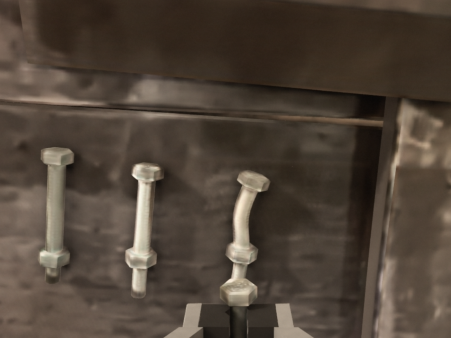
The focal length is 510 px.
11cm forward along the gripper axis — would that still leave it short of the silver bolt at pixel (234,249)?
Nope.
